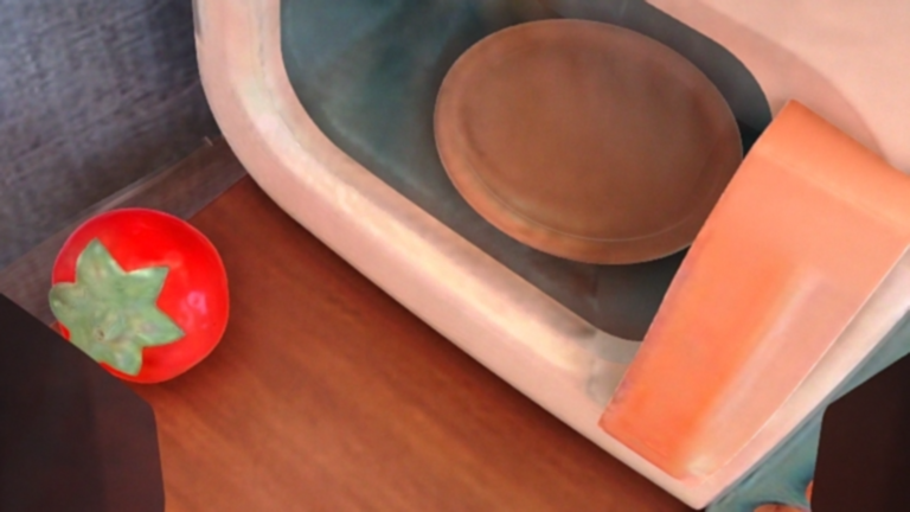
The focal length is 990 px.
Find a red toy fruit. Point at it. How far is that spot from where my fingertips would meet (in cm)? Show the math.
Where the fingertips would meet: at (488, 454), depth ≈ 9.4 cm
Red toy fruit: at (140, 292), depth ≈ 21.8 cm
Ahead = object depth - fingertip depth = 21.8 - 9.4 = 12.4 cm
Right of the fingertips ≈ -7.3 cm
Down from the fingertips ≈ -1.1 cm
Straight-line distance = √(ahead² + right² + down²) = √(12.4² + (-7.3)² + (-1.1)²) = 14.4 cm
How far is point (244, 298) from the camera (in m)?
0.262
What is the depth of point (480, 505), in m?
0.238
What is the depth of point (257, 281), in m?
0.266
